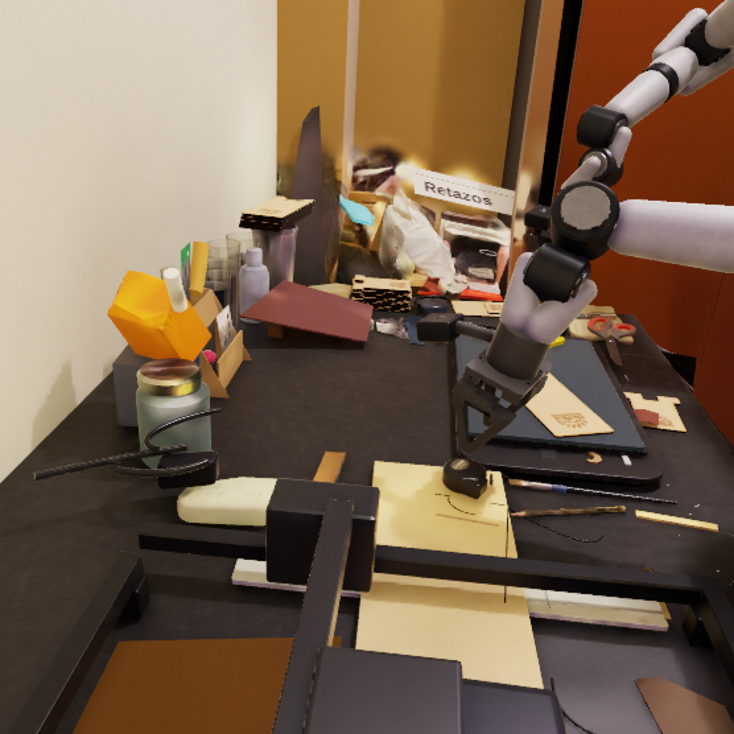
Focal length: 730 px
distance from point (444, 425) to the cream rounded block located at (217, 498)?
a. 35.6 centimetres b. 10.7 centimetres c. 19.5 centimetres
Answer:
a. 35.6 centimetres
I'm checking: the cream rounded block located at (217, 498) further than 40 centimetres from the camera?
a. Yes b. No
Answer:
a. Yes
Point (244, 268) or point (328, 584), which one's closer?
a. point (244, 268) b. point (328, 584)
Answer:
b. point (328, 584)
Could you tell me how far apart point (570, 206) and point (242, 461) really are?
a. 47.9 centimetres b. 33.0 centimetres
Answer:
a. 47.9 centimetres
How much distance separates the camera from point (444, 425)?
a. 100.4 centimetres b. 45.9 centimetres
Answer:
a. 100.4 centimetres
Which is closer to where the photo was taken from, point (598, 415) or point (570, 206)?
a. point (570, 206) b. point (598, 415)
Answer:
a. point (570, 206)
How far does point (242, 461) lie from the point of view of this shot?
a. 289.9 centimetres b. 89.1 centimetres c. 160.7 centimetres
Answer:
b. 89.1 centimetres
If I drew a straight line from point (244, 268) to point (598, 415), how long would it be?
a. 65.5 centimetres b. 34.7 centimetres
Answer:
a. 65.5 centimetres
